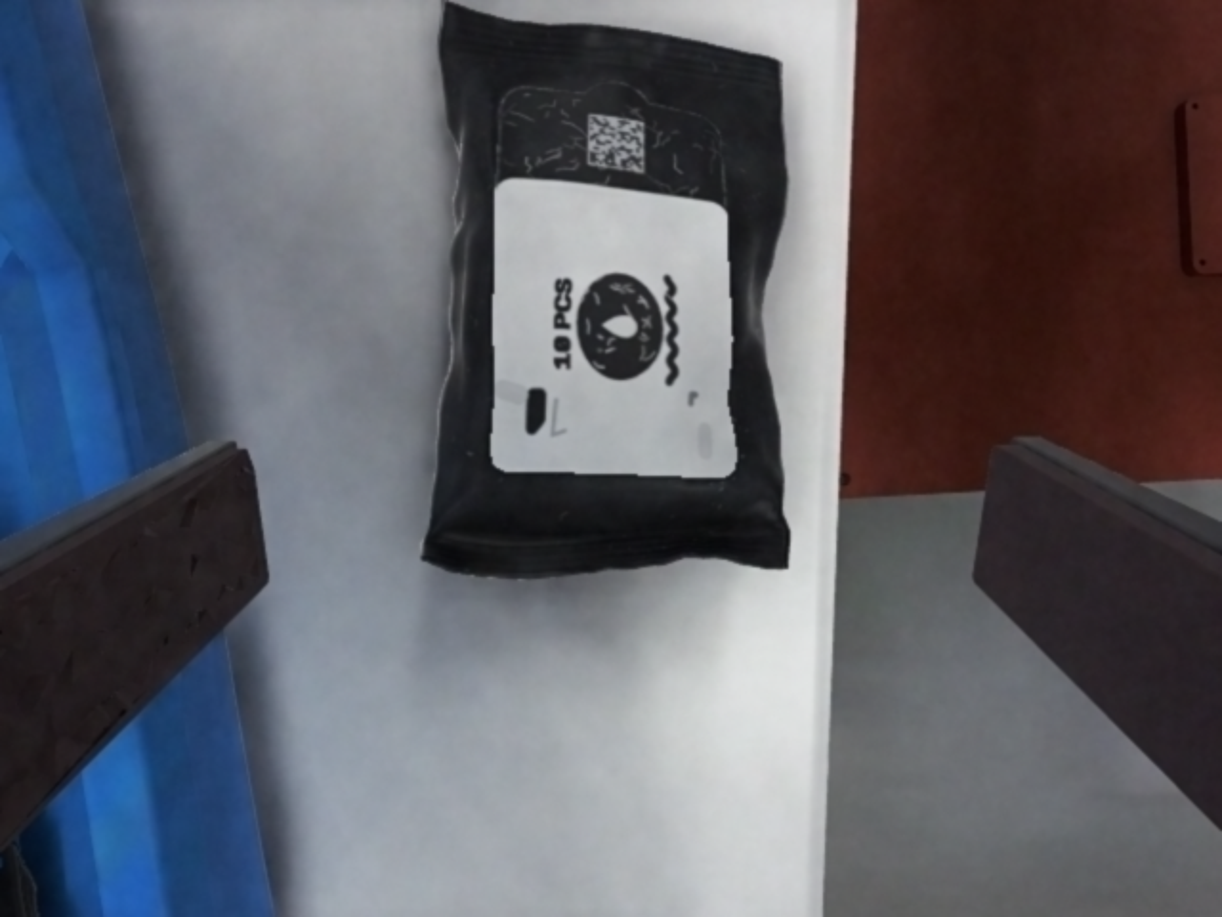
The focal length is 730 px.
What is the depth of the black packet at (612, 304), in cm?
17.6
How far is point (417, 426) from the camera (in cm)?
19.7
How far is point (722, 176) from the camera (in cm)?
17.5
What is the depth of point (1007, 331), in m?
0.710
